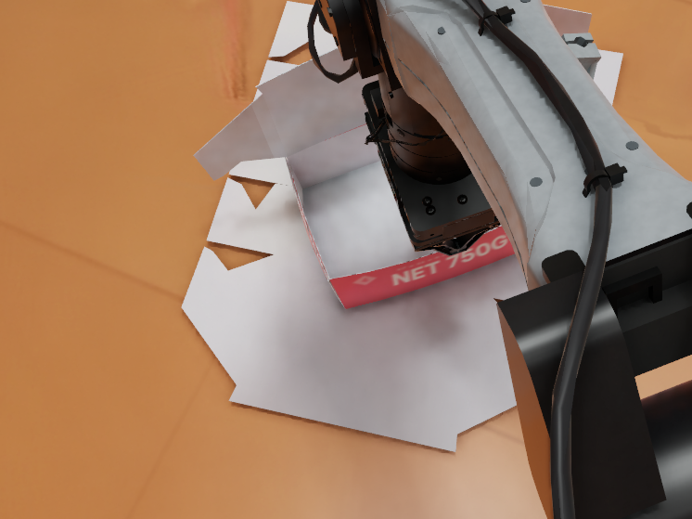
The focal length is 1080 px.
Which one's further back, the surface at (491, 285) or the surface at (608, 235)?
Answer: the surface at (491, 285)
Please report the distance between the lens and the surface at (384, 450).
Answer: 30.6 inches
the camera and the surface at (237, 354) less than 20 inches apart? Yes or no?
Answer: no
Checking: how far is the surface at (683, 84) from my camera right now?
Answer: 34.1 inches
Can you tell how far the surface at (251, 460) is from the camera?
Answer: 31.0 inches
